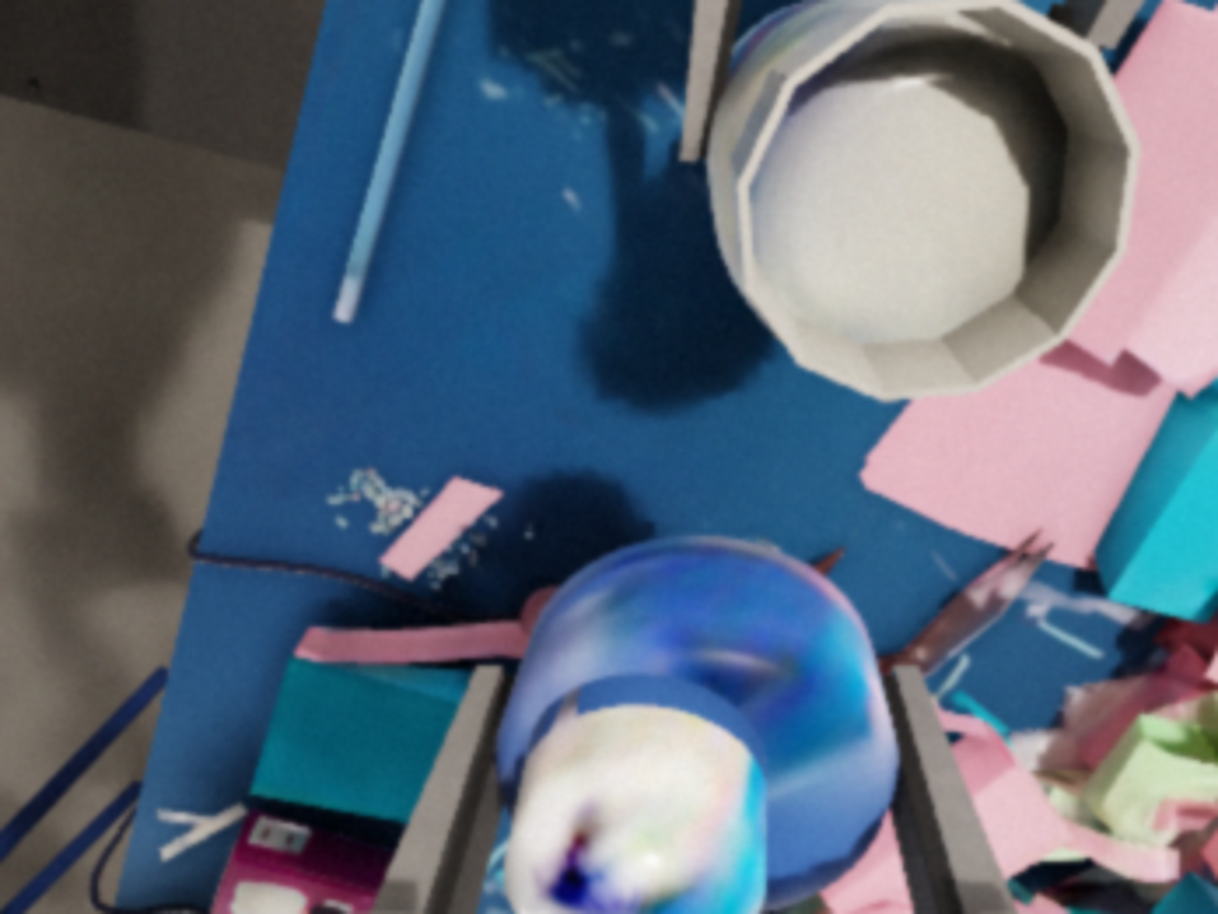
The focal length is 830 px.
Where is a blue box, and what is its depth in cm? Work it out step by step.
Location: (330, 716)
Opposite edges: (370, 815), (405, 631)
Apparent span = sqrt((405 - 370)**2 + (815 - 631)**2) = 187 px
Physical span ~ 8.5 cm
Depth = focal length * physical span / apparent span = 830 * 8.5 / 187 = 37.7 cm
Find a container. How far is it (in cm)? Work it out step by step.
Location: (908, 218)
Opposite edges: (711, 197), (1133, 197)
Apparent span = 1133 - 711 = 422 px
Physical span ~ 6.8 cm
Depth = focal length * physical span / apparent span = 830 * 6.8 / 422 = 13.4 cm
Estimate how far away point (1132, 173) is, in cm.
11.0
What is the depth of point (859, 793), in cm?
12.0
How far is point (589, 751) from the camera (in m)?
0.101
